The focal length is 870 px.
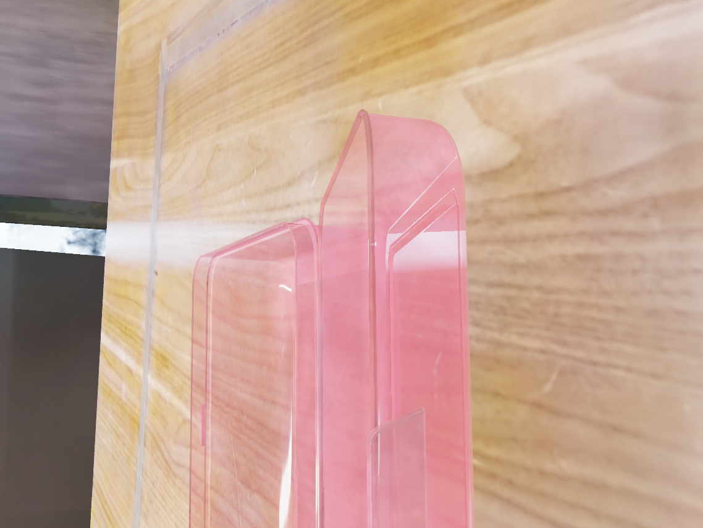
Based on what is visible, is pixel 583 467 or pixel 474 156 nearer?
pixel 583 467

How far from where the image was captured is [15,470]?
75.84 inches

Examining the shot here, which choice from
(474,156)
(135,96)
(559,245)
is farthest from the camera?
(135,96)

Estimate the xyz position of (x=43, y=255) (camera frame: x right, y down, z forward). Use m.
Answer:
(-0.683, -0.020, 1.938)

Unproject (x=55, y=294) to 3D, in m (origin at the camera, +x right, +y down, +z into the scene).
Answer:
(-0.661, 0.068, 1.951)

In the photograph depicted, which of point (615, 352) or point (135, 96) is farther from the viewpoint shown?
point (135, 96)

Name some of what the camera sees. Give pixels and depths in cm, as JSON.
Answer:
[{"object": "pink pencil case", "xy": [378, 380], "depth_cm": 15.9}]

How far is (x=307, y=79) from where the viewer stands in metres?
0.400

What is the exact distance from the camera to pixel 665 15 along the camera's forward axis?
20.0 cm

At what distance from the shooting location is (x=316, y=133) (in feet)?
1.270

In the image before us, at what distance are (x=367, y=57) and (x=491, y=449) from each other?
16.5cm

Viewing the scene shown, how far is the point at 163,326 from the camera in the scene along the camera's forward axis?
0.637 meters

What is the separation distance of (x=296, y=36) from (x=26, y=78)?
1.697 m

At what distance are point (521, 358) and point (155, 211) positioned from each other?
48.2 cm

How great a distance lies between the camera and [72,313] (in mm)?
1968

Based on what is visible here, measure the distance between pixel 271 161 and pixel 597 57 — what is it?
24.2 centimetres

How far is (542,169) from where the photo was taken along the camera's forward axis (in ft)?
0.784

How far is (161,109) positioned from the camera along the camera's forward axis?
2.209 feet
